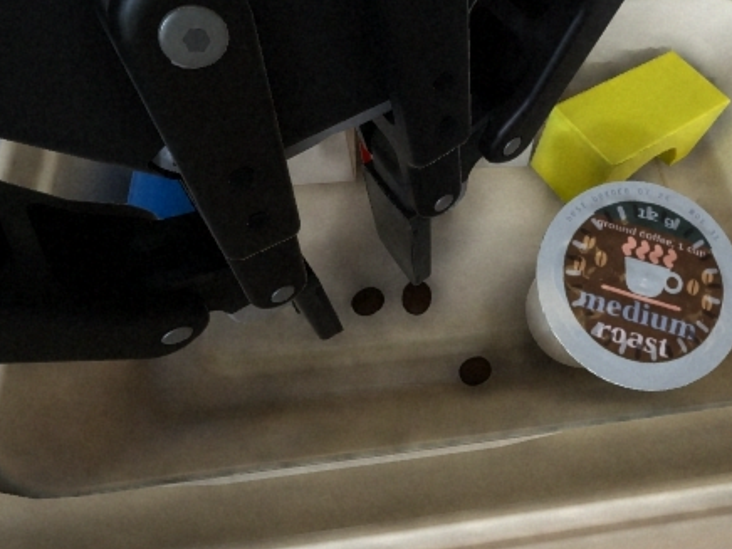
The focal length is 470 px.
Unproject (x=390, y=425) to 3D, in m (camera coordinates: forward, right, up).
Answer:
(0.119, 0.008, -0.038)

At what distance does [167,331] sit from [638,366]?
0.308 feet

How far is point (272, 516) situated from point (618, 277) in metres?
0.088

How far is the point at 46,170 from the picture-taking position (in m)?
0.146

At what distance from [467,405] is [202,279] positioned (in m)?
0.074

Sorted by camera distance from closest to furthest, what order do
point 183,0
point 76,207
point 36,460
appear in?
point 183,0
point 76,207
point 36,460

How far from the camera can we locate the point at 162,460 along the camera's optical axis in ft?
0.393

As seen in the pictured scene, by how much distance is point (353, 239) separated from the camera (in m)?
0.166

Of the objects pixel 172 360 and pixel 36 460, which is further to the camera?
pixel 172 360

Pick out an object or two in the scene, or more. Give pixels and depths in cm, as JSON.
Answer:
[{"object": "small cup", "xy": [667, 316], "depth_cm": 9.6}, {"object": "yellow block", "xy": [665, 115], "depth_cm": 13.9}]

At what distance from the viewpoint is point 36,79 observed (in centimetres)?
4.9

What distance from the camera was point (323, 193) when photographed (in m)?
0.175

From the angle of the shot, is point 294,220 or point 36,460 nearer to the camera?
point 294,220

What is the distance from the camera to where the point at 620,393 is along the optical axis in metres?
0.115

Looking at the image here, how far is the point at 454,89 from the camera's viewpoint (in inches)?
2.67

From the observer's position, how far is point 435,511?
0.090 metres

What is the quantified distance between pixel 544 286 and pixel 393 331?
59 mm

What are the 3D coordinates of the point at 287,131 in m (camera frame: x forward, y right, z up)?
(0.068, -0.010, 0.019)
